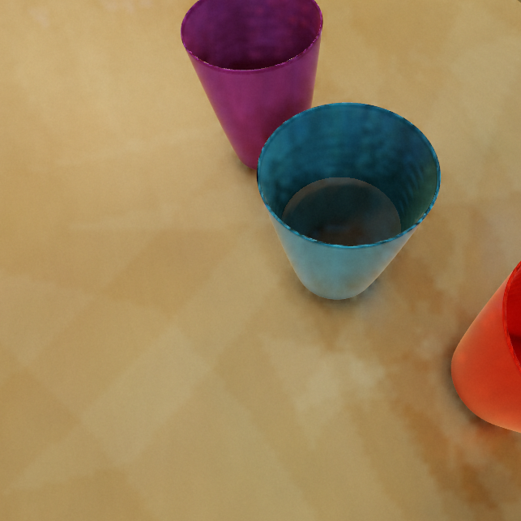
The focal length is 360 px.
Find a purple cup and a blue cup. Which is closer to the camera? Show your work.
Purple cup: at (225, 37), depth ≈ 22.5 cm
Blue cup: at (377, 165), depth ≈ 18.8 cm
Comparison: 18.8 < 22.5
Answer: blue cup
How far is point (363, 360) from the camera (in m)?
0.205
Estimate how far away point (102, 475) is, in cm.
18.7
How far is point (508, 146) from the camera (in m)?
0.262
